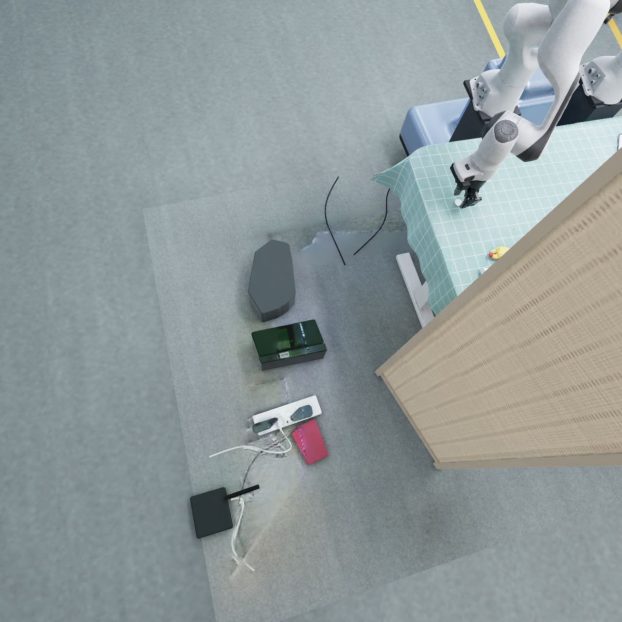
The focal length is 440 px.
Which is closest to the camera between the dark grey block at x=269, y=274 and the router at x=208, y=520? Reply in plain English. The router is the nearer one.
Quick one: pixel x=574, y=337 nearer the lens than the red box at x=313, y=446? yes
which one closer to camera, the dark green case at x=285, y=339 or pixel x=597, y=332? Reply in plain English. Pixel x=597, y=332 is closer.
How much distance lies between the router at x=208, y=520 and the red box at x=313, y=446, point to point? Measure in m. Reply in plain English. Estimated: 0.52 m.
